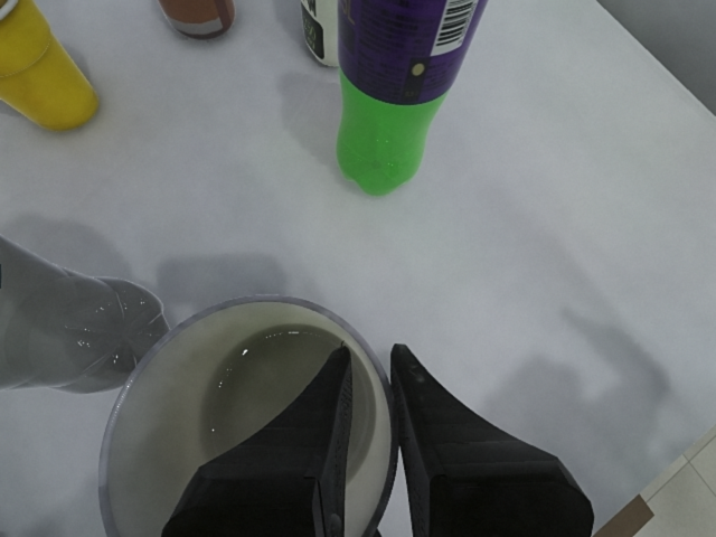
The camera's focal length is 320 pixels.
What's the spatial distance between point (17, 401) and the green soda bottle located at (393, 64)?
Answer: 277 mm
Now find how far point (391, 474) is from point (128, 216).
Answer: 241 mm
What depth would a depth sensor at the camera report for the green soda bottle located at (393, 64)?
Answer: 131 mm
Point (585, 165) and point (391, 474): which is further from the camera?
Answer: point (585, 165)
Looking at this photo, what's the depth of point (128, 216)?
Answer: 227 mm
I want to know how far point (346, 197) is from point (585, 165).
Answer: 204 mm
